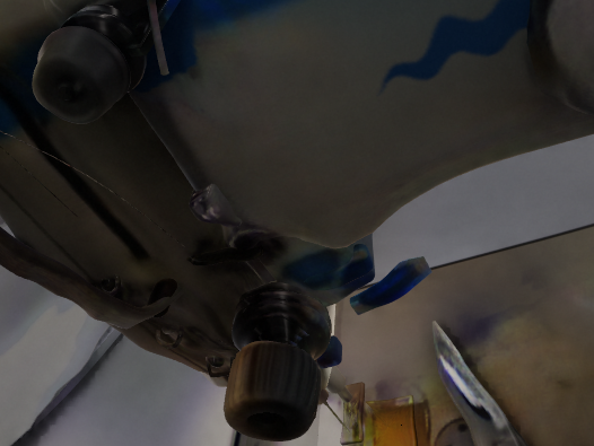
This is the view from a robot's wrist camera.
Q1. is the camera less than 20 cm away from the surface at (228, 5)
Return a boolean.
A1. true

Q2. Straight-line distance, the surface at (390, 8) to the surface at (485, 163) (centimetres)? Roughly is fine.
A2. They're about 4 cm apart.

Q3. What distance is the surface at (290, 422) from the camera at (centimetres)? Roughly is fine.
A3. Around 14 cm.

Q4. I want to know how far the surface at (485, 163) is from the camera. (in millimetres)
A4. About 131 mm.

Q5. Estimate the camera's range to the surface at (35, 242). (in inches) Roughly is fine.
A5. 7 in, roughly.

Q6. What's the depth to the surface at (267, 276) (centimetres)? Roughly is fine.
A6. Somewhere near 17 cm.

